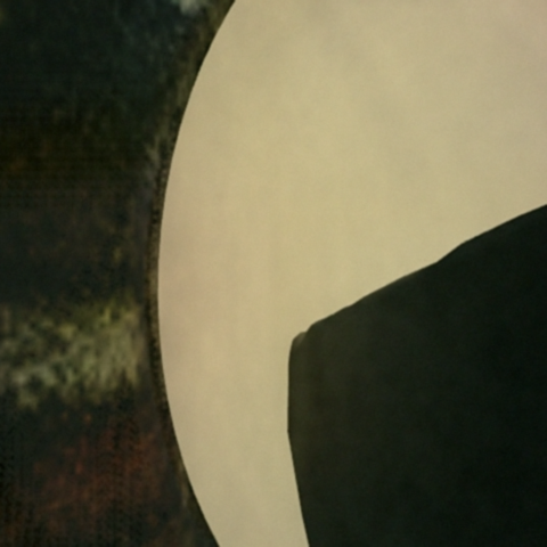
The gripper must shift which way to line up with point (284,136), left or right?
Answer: Right, no doubt.
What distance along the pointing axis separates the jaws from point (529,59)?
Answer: Point (529,59): 112 millimeters.
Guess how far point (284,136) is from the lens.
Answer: 142 millimeters from the camera.
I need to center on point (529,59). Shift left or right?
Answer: I'm going with right.
